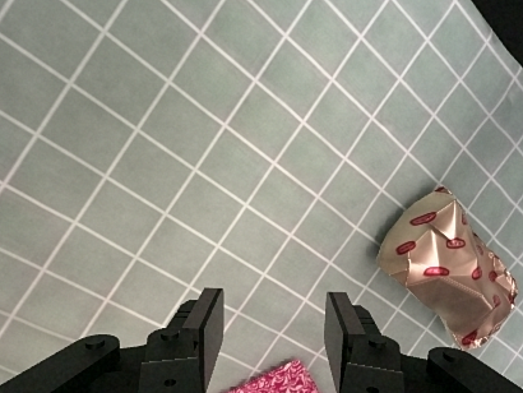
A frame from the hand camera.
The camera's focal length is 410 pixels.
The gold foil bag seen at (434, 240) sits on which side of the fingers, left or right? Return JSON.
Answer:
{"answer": "right"}
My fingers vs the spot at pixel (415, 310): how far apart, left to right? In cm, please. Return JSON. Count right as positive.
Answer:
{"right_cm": 13.7}
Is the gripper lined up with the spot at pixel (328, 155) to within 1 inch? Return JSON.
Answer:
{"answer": false}
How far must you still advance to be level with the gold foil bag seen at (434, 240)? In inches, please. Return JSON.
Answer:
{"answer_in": 7.5}
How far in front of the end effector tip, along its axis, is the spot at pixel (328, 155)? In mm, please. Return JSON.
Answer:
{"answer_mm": 198}
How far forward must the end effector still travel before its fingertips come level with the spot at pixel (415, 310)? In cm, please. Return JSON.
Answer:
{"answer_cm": 24.7}
